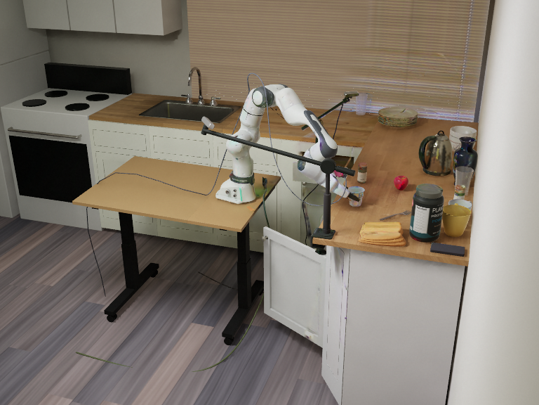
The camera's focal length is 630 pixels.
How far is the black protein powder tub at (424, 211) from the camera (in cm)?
263.8
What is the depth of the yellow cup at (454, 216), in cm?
295.3
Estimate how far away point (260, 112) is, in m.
3.243
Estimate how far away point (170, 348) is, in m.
3.605
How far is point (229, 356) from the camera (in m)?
3.540
